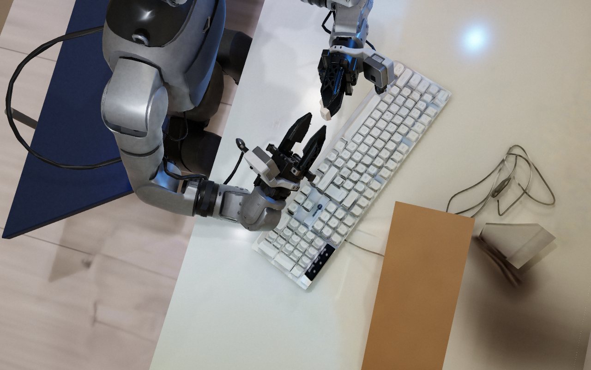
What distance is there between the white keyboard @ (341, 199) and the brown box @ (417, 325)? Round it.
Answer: Around 0.27 metres, point to point.
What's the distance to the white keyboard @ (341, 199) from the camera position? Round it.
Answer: Roughly 1.00 metres.
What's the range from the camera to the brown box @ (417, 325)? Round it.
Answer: 0.83 metres from the camera.
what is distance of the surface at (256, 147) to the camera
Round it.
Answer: Roughly 0.84 metres.
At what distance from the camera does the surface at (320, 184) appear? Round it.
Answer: Depth: 1.01 metres.
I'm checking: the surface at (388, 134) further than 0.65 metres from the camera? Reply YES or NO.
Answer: YES
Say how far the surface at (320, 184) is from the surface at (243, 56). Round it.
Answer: My estimate is 0.37 metres.
